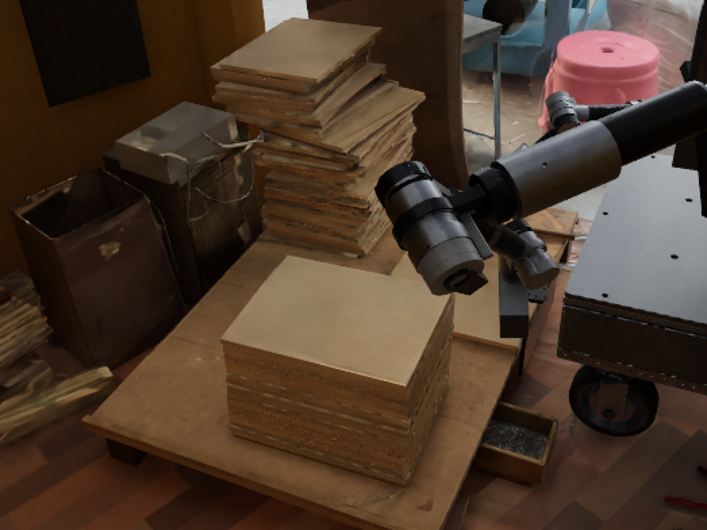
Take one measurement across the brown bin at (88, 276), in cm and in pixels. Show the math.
Physical span: about 41.7 cm
Edge pixels: (68, 180), (131, 359)
Apparent span = sqrt((131 - 68)^2 + (359 - 180)^2) = 190 px
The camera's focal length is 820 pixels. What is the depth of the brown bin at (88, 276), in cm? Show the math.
Distance from the camera = focal length * physical span / apparent span = 820 * 41.7 / 190 = 180.0 cm
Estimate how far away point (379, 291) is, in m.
1.40
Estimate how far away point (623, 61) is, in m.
2.59
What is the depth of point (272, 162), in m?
1.82
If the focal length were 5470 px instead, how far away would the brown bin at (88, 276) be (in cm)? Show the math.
Distance from the camera = focal length * physical span / apparent span = 5470 * 41.7 / 190 = 1200.5 cm
